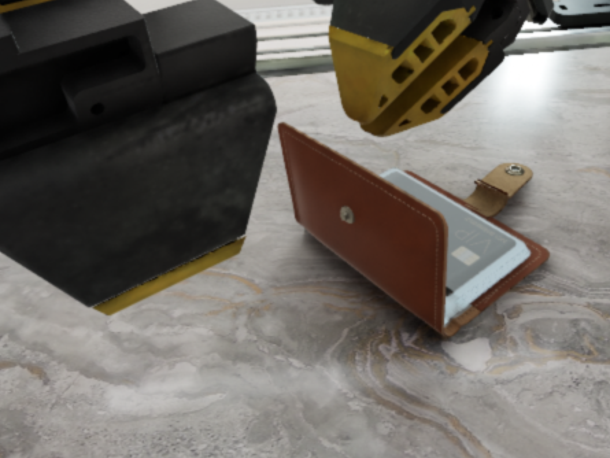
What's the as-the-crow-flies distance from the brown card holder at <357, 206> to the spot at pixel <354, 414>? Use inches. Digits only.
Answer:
3.4
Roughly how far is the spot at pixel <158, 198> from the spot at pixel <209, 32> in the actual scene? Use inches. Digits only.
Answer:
1.3
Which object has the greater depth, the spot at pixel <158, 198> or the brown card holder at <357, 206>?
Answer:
brown card holder at <357, 206>
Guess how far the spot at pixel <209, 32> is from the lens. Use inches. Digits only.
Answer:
4.1
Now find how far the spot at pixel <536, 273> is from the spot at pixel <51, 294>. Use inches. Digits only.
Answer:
9.8
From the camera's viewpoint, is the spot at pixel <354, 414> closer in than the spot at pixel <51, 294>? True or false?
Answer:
True
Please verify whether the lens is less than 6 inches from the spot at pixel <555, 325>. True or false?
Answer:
False
